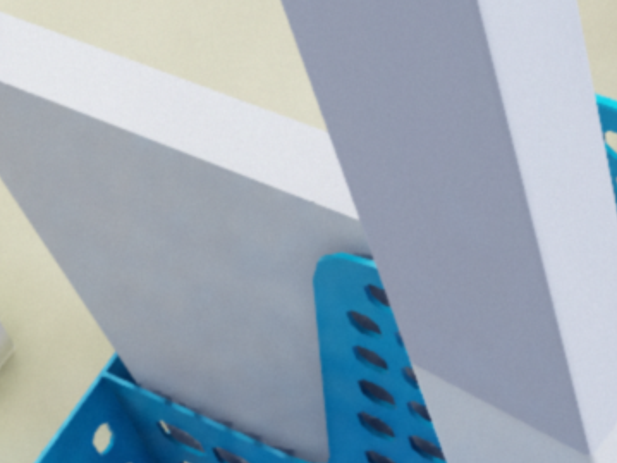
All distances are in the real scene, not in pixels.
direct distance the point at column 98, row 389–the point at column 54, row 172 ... 15.2 centimetres
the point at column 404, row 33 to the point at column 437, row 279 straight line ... 8.3 centimetres
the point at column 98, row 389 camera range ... 83.2 centimetres
